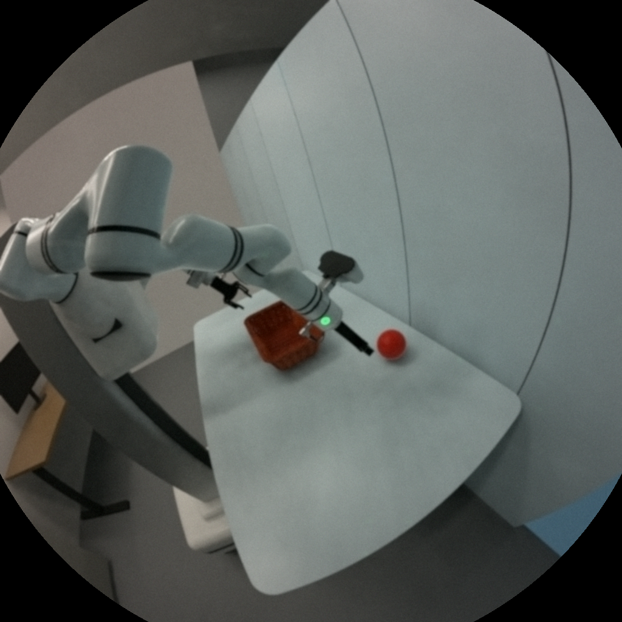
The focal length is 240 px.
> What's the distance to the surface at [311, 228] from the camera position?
104.7 centimetres.
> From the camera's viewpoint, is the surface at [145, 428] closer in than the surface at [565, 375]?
Nope.
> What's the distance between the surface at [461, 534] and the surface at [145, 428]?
127.9 centimetres.
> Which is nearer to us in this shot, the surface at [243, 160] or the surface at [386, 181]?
The surface at [386, 181].
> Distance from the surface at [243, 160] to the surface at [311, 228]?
89.9 centimetres.
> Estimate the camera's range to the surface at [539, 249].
27.5 centimetres.
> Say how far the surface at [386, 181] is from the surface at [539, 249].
40.2 centimetres.
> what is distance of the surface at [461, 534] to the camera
57.0 centimetres.
